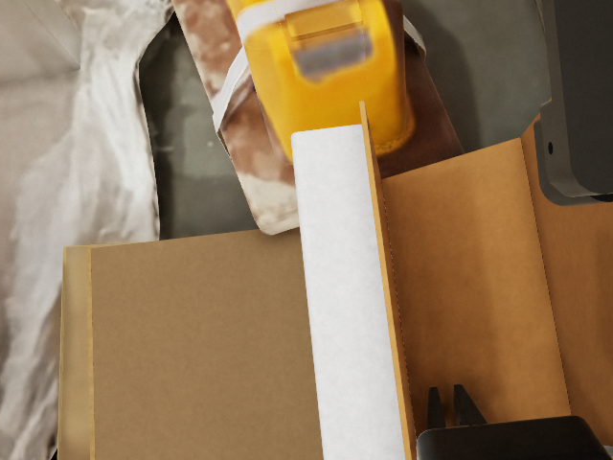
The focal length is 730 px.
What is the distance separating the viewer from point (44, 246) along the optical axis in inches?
16.90

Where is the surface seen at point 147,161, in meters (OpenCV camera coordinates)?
(-0.093, -0.040, 0.430)

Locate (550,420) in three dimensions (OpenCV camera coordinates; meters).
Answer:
(0.058, 0.045, 0.173)

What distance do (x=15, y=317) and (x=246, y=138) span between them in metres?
0.174

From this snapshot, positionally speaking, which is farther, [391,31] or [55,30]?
[55,30]

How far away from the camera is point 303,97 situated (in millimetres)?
310

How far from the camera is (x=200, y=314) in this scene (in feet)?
1.241

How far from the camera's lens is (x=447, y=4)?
17.88 inches

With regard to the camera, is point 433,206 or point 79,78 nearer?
point 433,206

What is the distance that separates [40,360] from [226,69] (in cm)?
19.5

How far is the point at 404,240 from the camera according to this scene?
1.105ft

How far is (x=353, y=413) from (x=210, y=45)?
22.9 centimetres

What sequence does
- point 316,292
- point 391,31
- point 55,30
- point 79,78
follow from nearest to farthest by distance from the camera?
1. point 316,292
2. point 391,31
3. point 55,30
4. point 79,78

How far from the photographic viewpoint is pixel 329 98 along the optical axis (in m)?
0.315

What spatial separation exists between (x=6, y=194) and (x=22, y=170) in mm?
17

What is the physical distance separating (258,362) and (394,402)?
141 millimetres

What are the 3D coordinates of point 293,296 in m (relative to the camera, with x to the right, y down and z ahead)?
(-0.007, 0.034, 0.377)

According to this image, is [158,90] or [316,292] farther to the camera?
[158,90]

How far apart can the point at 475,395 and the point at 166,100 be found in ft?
0.865

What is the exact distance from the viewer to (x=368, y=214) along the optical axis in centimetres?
25.6

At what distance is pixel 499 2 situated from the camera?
452 mm

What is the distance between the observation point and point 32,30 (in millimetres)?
392

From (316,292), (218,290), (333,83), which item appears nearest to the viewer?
(316,292)
